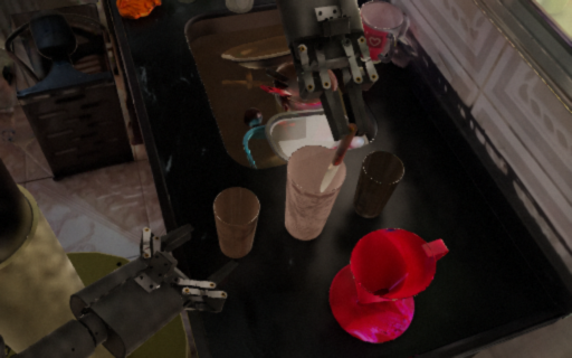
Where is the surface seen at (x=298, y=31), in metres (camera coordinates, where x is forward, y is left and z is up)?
(0.590, -0.015, 0.170)

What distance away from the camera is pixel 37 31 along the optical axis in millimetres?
1536

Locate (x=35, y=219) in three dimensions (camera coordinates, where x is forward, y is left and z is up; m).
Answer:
(0.694, 0.342, -0.056)

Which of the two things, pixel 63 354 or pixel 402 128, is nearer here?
pixel 63 354

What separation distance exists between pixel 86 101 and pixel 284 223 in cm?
105.1

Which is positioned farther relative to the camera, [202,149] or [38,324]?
[202,149]

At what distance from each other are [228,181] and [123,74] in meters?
0.987

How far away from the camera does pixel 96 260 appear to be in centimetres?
131.3

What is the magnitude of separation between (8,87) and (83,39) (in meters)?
0.348

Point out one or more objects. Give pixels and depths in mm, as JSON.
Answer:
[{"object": "red coffee filter holder", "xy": [380, 284], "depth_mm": 758}, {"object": "deep plate", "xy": [266, 64], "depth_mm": 1082}, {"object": "brown handled table knife", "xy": [335, 158], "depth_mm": 649}, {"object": "glass", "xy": [389, 173], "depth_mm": 826}]

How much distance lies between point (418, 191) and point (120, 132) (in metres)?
1.213

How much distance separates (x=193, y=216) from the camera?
831mm

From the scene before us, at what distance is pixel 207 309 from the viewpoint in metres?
0.674

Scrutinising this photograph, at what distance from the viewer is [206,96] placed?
38.83 inches

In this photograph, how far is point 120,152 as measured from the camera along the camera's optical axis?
1.863m

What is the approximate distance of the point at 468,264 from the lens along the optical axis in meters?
0.824

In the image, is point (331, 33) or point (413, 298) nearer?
point (331, 33)

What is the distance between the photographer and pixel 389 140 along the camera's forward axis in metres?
0.963
